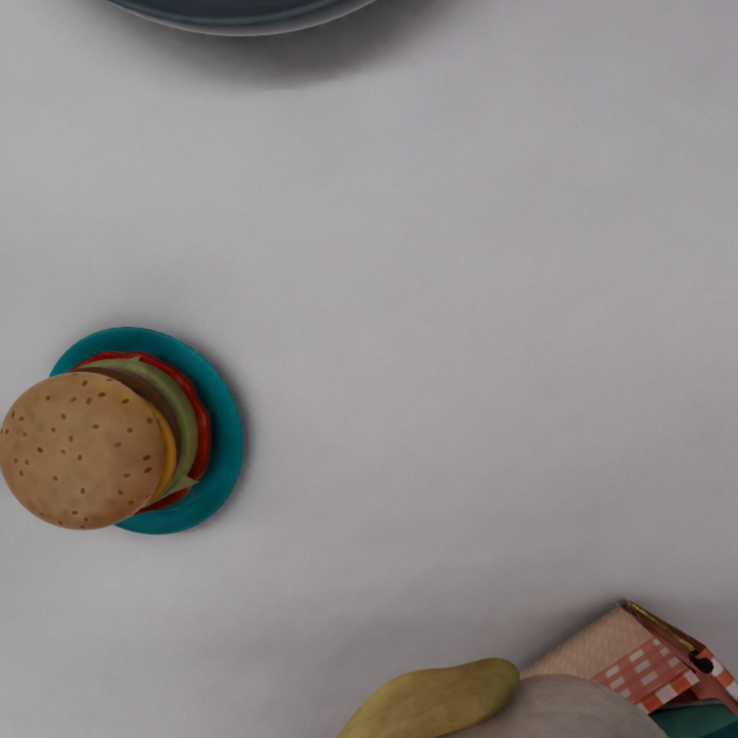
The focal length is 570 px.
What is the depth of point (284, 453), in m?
0.286
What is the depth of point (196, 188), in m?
0.269
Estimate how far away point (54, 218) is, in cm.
27.8
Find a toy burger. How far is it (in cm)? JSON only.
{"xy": [74, 443], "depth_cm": 22.3}
